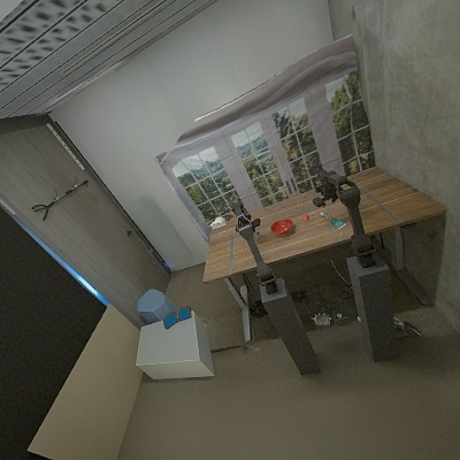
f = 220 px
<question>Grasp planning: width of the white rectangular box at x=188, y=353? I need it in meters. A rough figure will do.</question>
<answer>It measures about 0.7 m.</answer>
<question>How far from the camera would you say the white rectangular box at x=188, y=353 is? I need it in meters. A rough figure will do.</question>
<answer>Its depth is about 1.9 m.</answer>
